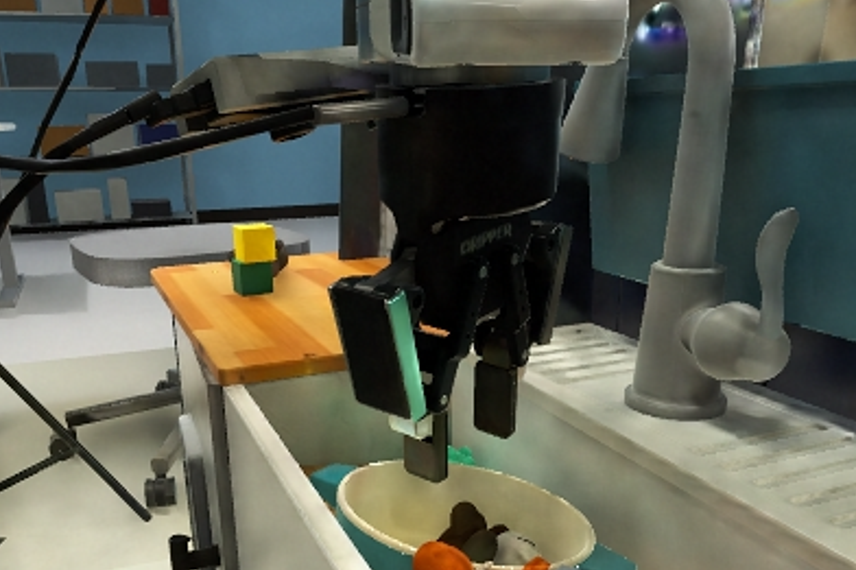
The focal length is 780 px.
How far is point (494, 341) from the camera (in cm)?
38.2
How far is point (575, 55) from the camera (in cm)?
22.8
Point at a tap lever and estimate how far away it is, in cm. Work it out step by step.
Location: (767, 267)
Opposite edges: (761, 336), (780, 212)
Apparent size = sqrt((780 - 761)^2 + (336 - 212)^2) = 125 px
True size ≈ 5.3 cm
Distance from the camera = focal length * true size / apparent size = 780 * 5.3 / 125 = 33.1 cm
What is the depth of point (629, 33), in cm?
40.9
